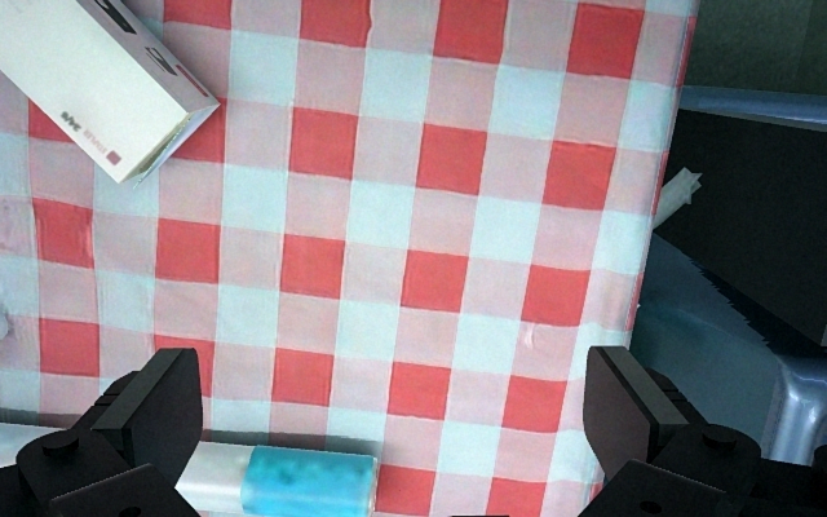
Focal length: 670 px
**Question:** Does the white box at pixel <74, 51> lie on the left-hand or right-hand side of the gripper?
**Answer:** left

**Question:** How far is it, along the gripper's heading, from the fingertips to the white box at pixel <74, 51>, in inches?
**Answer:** about 8.8 inches

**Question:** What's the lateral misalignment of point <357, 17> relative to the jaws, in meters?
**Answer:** left by 0.022 meters

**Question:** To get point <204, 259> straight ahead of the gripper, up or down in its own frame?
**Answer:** down

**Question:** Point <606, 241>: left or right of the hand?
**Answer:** right

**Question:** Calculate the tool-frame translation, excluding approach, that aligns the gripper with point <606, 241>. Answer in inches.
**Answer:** right by 5.4 inches, down by 1.5 inches

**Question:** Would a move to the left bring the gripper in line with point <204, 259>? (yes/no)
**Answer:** yes

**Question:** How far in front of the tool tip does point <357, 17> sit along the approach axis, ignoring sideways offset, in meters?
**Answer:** about 0.281 meters

